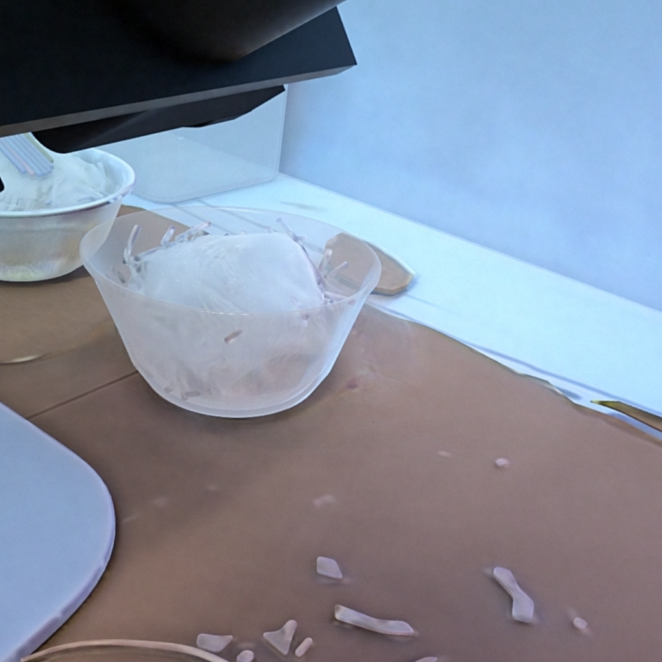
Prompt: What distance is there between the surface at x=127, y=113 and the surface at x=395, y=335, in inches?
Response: 10.4

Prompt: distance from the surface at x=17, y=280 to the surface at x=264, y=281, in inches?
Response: 6.7

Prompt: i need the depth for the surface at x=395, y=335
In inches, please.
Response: 14.7

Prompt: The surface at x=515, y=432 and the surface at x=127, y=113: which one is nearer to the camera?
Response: surface at x=127, y=113

